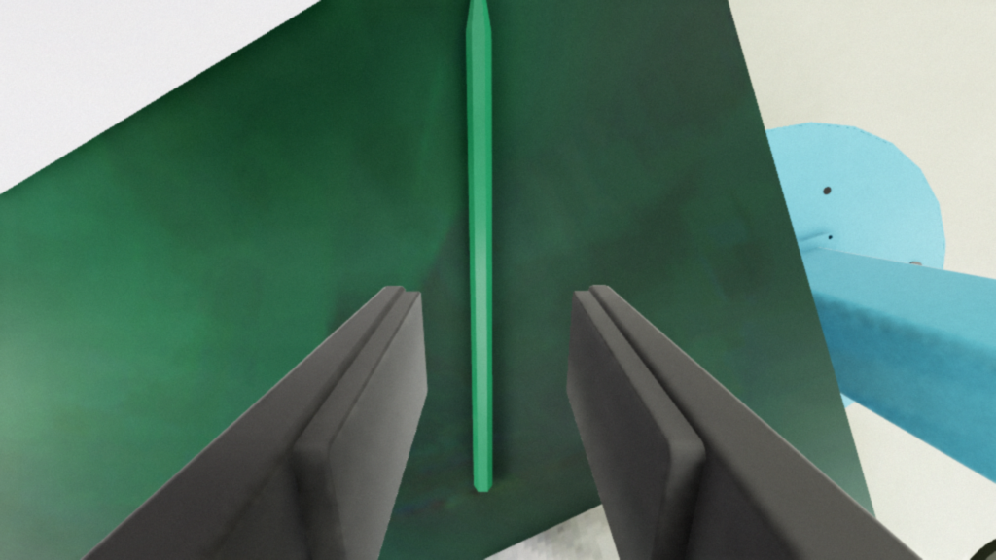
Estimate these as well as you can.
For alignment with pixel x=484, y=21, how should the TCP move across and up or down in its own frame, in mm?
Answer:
3 mm left, 71 mm up
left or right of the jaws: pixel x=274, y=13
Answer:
Left
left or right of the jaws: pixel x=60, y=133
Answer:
Left
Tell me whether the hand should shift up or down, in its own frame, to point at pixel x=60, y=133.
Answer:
Up
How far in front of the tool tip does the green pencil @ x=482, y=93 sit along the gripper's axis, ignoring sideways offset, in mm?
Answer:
About 49 mm
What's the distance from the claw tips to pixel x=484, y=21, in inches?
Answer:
About 3.4 in
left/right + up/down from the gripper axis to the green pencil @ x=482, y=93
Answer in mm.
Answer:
4 mm left, 53 mm up
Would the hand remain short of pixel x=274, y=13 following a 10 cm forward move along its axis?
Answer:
No
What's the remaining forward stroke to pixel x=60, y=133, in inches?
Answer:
About 1.7 in
